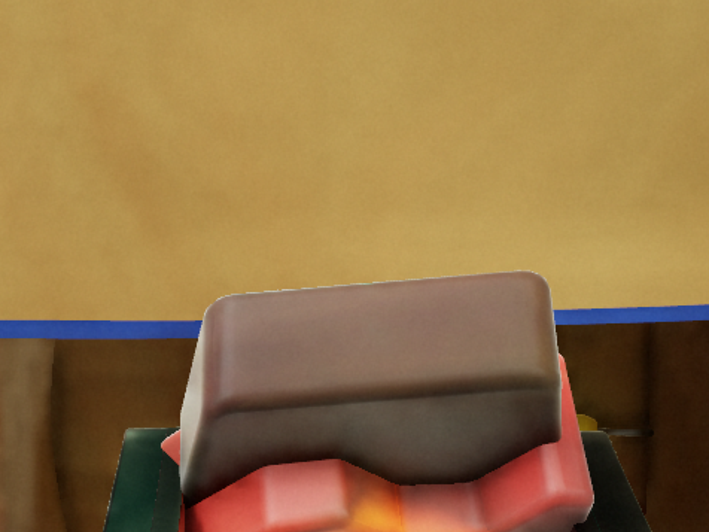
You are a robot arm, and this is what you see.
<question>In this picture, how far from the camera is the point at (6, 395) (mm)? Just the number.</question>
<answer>394</answer>
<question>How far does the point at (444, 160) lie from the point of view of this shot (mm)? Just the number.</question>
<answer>278</answer>
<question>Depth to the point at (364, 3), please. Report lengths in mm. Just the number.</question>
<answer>255</answer>
